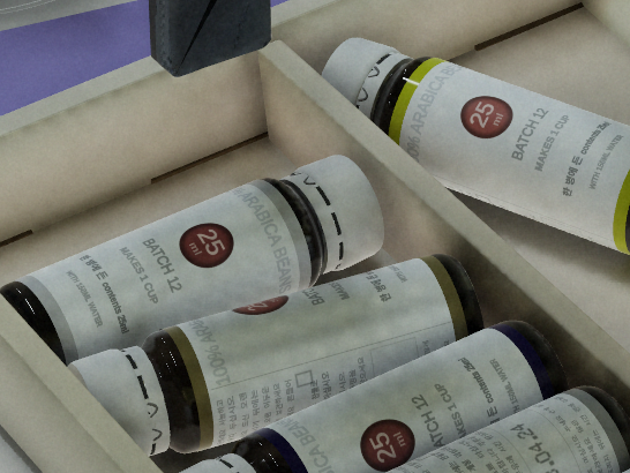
1. Less than 1200 millimeters between the lens and the white vial at (426, 114)?
Yes.
2. Please report the distance between the lens and the surface at (22, 215). Answer in a sentence.
The camera sees the surface at (22, 215) at a depth of 859 millimeters.
3. In this picture, how far from the camera is the surface at (120, 4)? Answer in a sentence.
The surface at (120, 4) appears at a camera distance of 928 millimeters.
4. In this photo, does the surface at (197, 276) lie less than 400 millimeters from the point the shot was taken from?
No.
5. From this vantage point, how far off is the surface at (628, 178)? Answer in a sentence.
The depth of the surface at (628, 178) is 837 millimeters.
6. Less than 1100 millimeters between the lens and the surface at (155, 297)?
Yes.
7. Distance, the surface at (628, 178) to the white vial at (426, 114)? Answer in a sentence.
The segment joining the surface at (628, 178) and the white vial at (426, 114) has a length of 46 millimeters.
